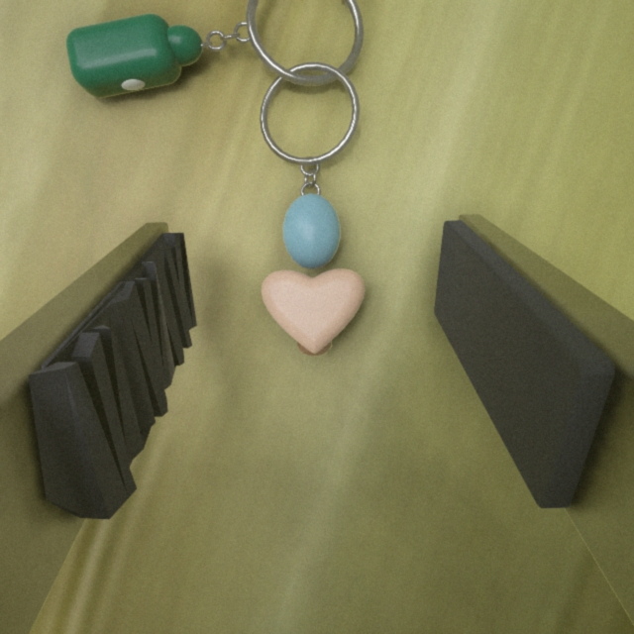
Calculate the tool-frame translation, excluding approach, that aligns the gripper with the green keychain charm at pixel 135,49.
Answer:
Left 0.037 metres / up 0.038 metres.
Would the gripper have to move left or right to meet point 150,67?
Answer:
Left.
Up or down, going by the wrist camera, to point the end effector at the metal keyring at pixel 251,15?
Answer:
Up.
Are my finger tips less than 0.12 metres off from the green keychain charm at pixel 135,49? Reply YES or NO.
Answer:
YES.
